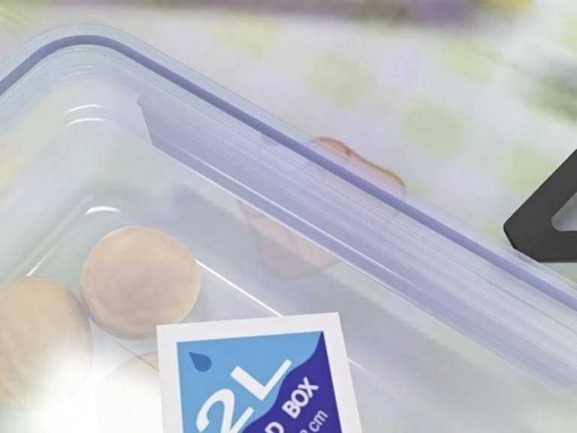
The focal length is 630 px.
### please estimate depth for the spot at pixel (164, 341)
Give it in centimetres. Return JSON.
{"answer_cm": 13.1}

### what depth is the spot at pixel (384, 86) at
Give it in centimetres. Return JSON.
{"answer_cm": 28.2}

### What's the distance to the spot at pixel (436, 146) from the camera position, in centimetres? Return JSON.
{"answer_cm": 26.9}

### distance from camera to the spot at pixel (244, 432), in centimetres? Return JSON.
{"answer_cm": 12.4}

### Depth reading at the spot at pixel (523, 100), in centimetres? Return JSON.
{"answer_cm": 28.8}

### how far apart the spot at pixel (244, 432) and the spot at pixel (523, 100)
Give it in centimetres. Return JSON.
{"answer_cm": 22.1}

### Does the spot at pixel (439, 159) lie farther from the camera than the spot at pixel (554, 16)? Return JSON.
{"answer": false}

